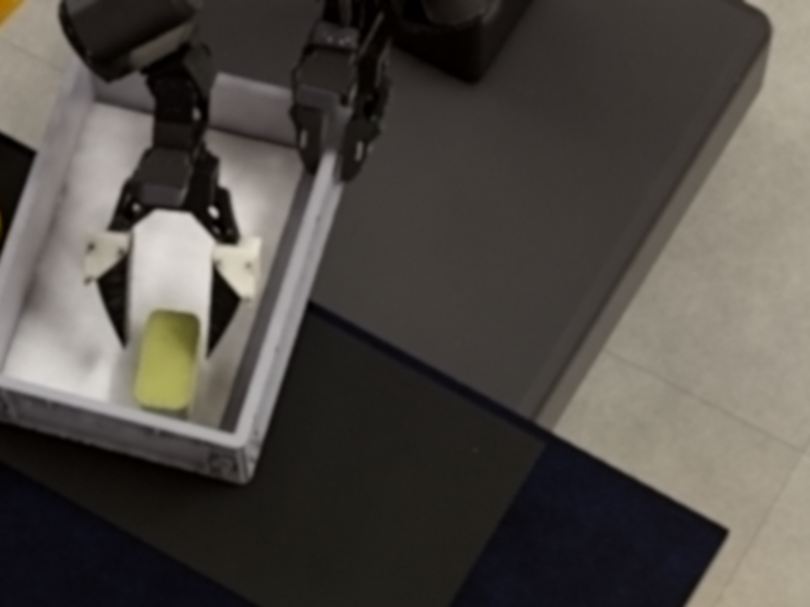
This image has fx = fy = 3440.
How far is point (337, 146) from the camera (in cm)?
351.5
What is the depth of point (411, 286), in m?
4.11
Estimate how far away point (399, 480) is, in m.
3.50
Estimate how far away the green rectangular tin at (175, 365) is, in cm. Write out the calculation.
True size: about 6.4 cm
Endpoints: (139, 359), (198, 369)
Size in the image = sqrt((198 - 139)^2 + (369 - 359)^2) = 60 px
Distance from the camera = focal length * true size / size in the image = 3440 * 6.4 / 60 = 366.9 cm
